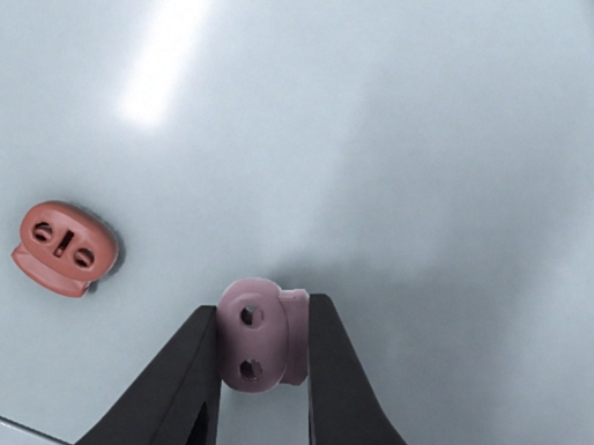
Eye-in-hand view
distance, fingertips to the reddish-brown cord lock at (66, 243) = 4.9 centimeters
